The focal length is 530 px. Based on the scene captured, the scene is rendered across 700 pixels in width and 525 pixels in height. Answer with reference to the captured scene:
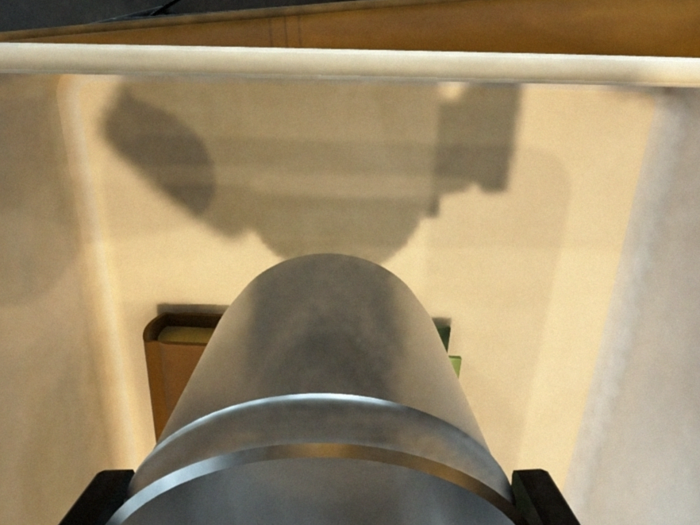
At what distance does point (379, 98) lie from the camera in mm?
225

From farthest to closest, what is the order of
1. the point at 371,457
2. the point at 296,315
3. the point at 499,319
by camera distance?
the point at 499,319 > the point at 296,315 > the point at 371,457

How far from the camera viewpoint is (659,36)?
22.5 centimetres

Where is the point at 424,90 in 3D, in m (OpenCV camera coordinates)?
(0.032, -0.073, 0.224)

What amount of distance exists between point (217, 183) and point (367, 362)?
17.1 cm

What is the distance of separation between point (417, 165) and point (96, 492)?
7.13 inches

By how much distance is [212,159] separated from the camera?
0.24 metres

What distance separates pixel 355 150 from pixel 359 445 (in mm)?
177

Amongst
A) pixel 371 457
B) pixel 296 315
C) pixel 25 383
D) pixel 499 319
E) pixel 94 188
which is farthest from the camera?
pixel 499 319

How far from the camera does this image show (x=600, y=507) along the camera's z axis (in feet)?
0.98

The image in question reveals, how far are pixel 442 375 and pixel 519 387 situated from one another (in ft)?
0.67

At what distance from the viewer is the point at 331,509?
0.463 ft

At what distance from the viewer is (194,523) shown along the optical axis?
12.1 cm

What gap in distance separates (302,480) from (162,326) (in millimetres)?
148

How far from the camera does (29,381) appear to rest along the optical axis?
21.9cm

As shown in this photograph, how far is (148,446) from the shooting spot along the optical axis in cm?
30.9

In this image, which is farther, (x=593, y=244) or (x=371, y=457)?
(x=593, y=244)

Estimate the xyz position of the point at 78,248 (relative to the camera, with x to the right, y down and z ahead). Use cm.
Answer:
(-12.8, -0.7, 24.9)

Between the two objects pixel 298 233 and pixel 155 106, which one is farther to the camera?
pixel 298 233

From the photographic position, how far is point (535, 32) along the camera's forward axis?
23.5 cm

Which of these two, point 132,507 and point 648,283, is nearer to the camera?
point 132,507

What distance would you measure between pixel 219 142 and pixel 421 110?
90 mm

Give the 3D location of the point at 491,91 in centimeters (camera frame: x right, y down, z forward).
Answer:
(6.0, -7.3, 22.4)
